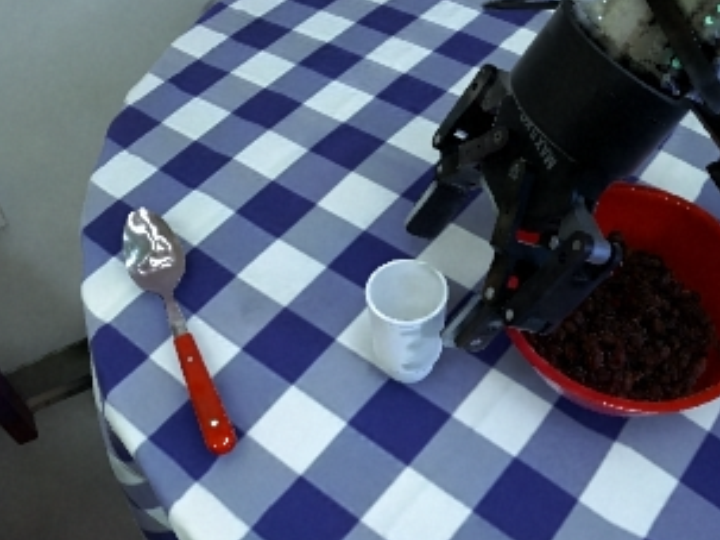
**What is the distance between point (3,455) and point (519,305), measured point to point?
A: 25.3 in
B: 47.2 in
C: 13.6 in**
B

**Is point (626,55) set back farther from the camera than point (559,362)?
A: No
B: Yes**
A

**i need the depth for point (485,120)
A: 16.5 in
B: 31.7 in**
A

